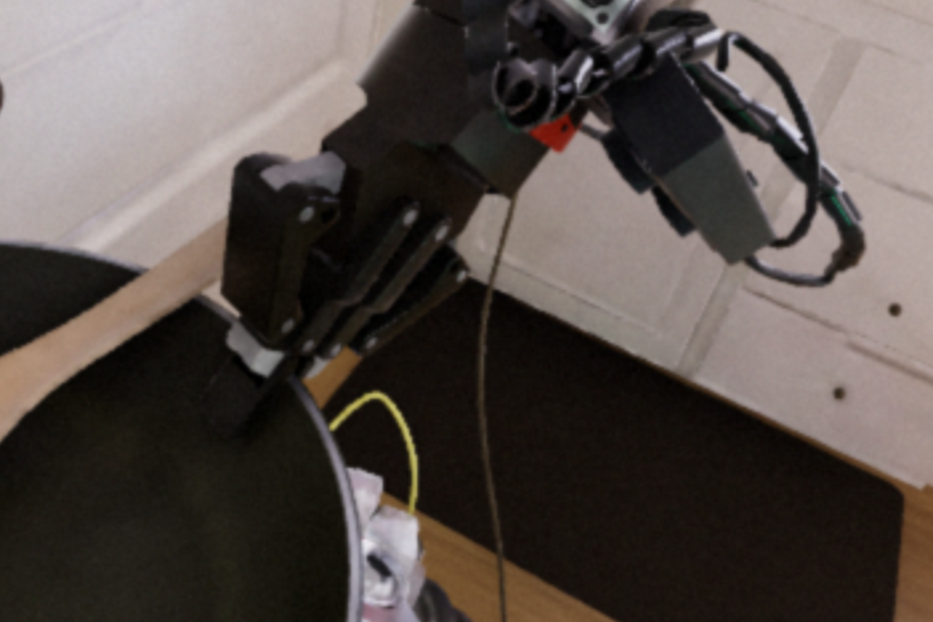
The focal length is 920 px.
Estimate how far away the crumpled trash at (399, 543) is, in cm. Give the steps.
Actual size ≈ 5.7 cm
Endpoints: (378, 510), (424, 581)
Size in pixels = √((424 − 378)² + (581 − 510)²) = 85 px
Depth = focal length × actual size / size in pixels = 920 × 5.7 / 85 = 61.7 cm
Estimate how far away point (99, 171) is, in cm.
98.9
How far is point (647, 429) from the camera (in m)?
1.683
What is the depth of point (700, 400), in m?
1.770
